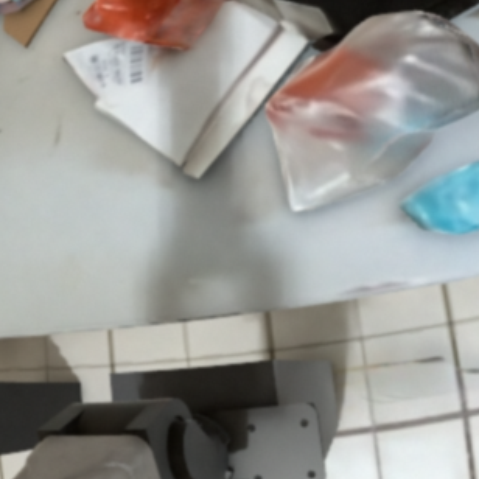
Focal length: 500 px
* **the clear plastic bag at <338, 112> depth value:** 36.8cm
* **the clear plastic bag at <338, 112> major axis length:** 18.4cm
* **the clear plastic bag at <338, 112> width estimate:** 11.7cm
* **the white paper packaging at <159, 80> depth from viewpoint:** 46.2cm
